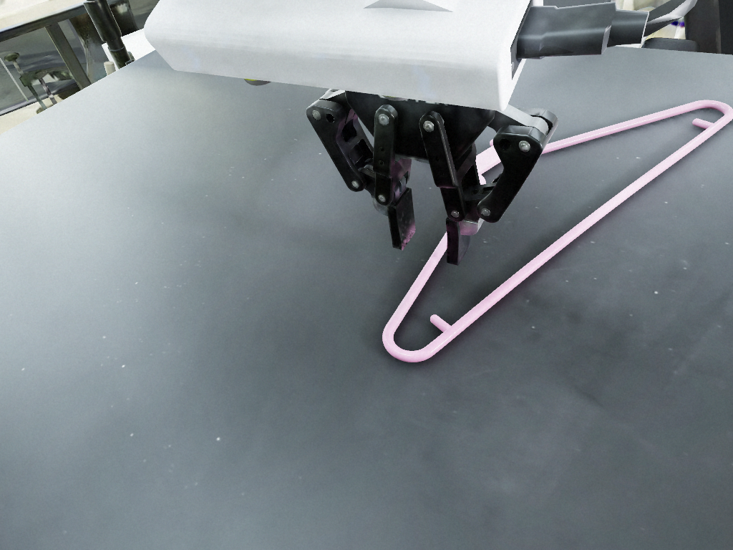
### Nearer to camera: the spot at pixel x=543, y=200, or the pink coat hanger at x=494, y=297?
the pink coat hanger at x=494, y=297

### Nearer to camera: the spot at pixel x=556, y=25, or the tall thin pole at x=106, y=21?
the spot at pixel x=556, y=25

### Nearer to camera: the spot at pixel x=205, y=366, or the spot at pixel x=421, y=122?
the spot at pixel x=421, y=122

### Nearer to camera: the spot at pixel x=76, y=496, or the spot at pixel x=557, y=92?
the spot at pixel x=76, y=496

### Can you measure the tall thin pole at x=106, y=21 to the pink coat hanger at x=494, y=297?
32.2 inches

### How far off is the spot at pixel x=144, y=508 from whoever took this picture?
10.5 inches

